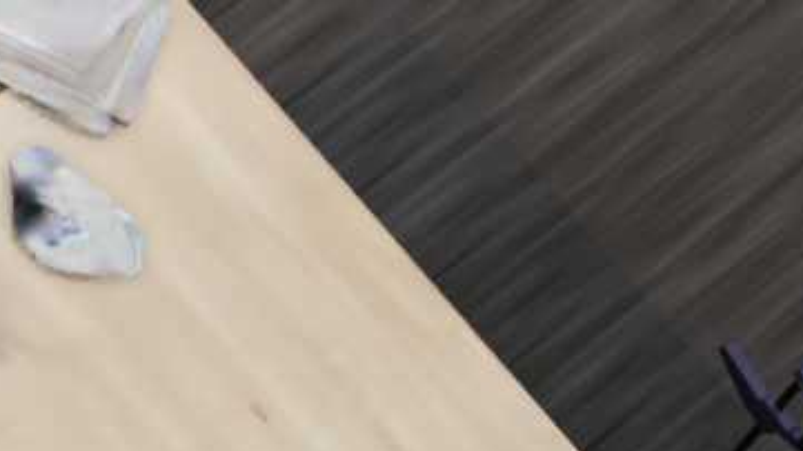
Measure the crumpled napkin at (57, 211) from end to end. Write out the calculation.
Physical span ≈ 17.3 cm
Edges: (9, 163), (123, 277)
Apparent span = √((123 - 9)² + (277 - 163)²) = 161 px
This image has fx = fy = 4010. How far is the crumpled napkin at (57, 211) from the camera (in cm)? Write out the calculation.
Depth = focal length · physical span / apparent span = 4010 · 17.3 / 161 = 430.9 cm
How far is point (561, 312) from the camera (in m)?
5.605
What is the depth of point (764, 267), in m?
5.726
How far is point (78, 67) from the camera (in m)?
4.349
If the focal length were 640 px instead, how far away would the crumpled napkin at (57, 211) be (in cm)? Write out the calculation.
Depth = focal length · physical span / apparent span = 640 · 17.3 / 161 = 68.8 cm
